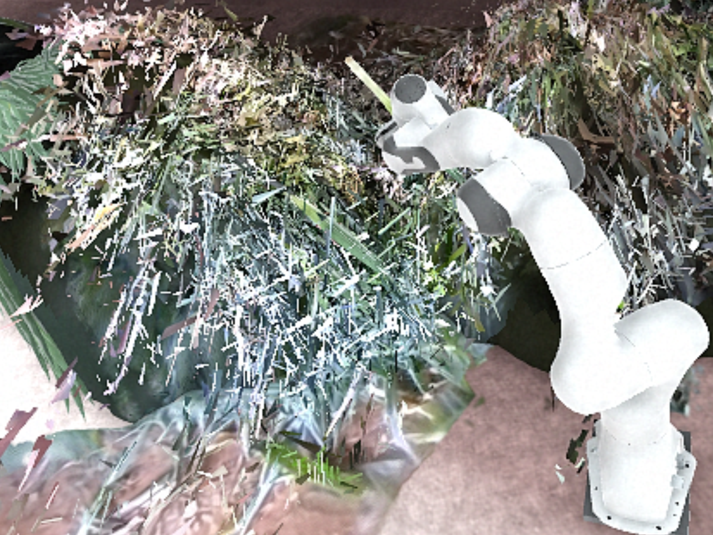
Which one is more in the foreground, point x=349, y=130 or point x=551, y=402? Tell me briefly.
Point x=551, y=402.

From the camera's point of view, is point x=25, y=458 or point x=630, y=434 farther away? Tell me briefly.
Looks like point x=25, y=458.

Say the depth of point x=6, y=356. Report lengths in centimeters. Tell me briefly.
Somewhere near 234 centimetres.

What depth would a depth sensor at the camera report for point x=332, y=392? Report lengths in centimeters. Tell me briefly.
Estimated at 175 centimetres.

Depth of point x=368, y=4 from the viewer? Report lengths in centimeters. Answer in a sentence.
It's about 322 centimetres away.

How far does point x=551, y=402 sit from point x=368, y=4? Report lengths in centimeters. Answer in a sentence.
That's roughly 230 centimetres.

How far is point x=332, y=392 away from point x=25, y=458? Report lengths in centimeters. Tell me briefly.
Estimated: 101 centimetres.

